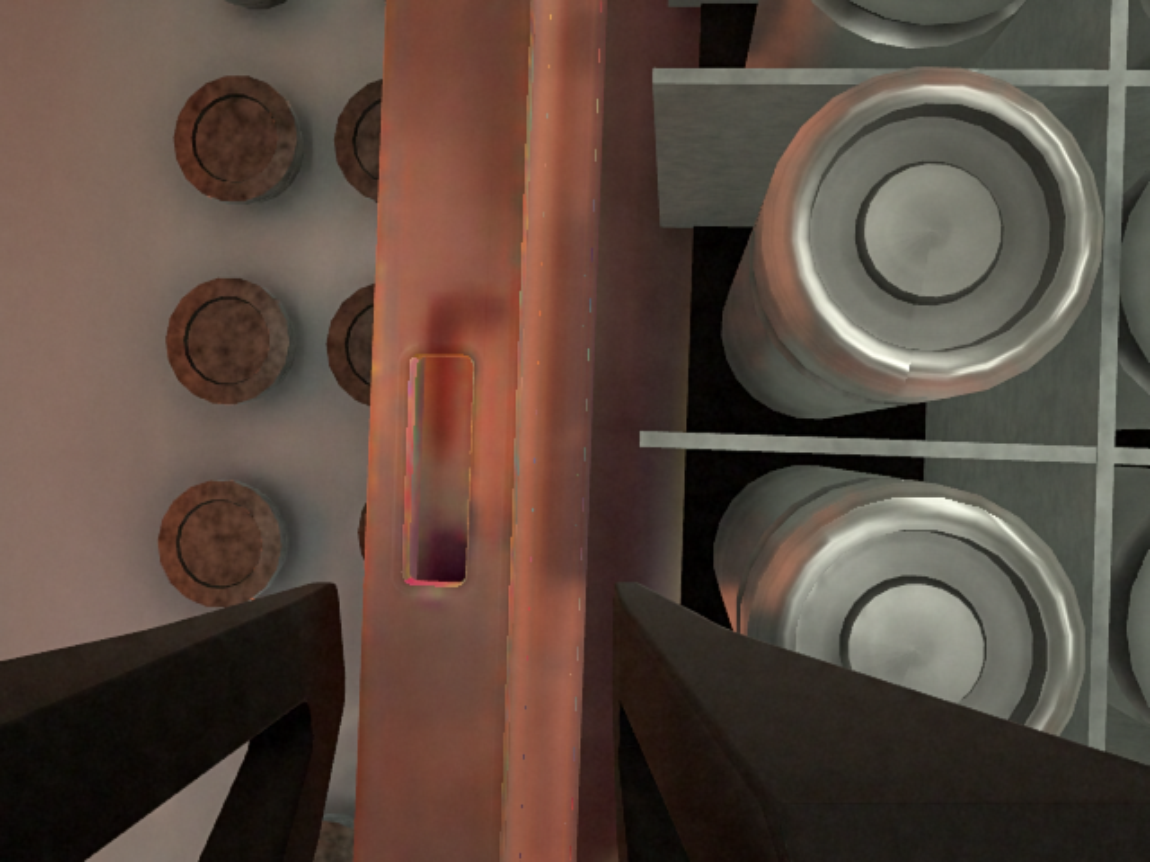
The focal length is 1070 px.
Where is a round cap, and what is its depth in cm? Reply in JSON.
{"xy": [234, 135], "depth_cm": 20.2}
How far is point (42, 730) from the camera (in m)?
0.056
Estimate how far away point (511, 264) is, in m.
0.102
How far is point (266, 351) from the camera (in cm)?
20.1
